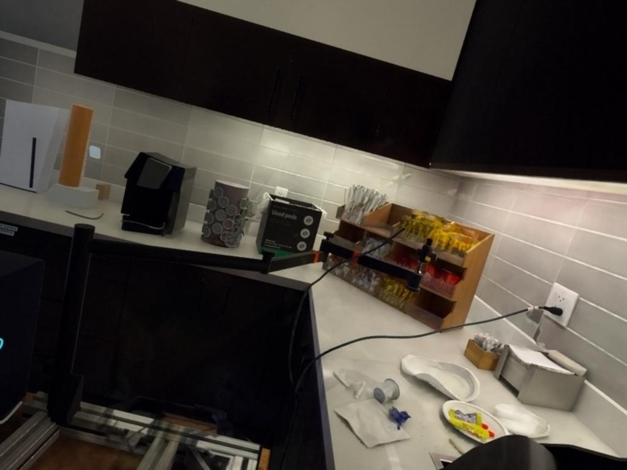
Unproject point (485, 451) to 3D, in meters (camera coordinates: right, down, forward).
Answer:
(0.142, 0.180, 0.330)

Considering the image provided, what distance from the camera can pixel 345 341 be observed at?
1200mm

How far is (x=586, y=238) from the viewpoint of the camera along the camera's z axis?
4.124 ft

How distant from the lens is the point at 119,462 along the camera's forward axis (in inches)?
25.15

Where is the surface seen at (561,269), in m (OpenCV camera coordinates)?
(0.830, 0.116, 1.329)

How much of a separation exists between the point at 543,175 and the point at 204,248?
134.2 centimetres

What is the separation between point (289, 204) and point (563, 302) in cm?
116.7

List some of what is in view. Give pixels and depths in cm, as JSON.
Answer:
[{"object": "metal napkin holder", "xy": [540, 386], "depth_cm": 109.3}, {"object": "white napkin", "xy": [363, 420], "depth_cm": 82.9}, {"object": "pod carousel", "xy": [229, 194], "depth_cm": 184.2}, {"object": "small brown box", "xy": [482, 359], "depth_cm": 125.0}, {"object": "coffee maker", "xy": [155, 175], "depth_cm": 172.8}]

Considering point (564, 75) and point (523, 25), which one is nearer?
point (564, 75)

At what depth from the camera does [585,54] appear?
3.204 ft

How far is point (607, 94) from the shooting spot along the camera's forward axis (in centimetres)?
86.9

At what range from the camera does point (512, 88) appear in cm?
128.7

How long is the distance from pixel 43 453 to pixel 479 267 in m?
1.423

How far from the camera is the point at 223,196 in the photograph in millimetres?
1829

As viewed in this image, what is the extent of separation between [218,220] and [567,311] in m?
1.422

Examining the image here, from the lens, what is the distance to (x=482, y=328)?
5.480 feet

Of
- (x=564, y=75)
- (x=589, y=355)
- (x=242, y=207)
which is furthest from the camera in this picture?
(x=242, y=207)

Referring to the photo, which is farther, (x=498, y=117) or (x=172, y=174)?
(x=172, y=174)
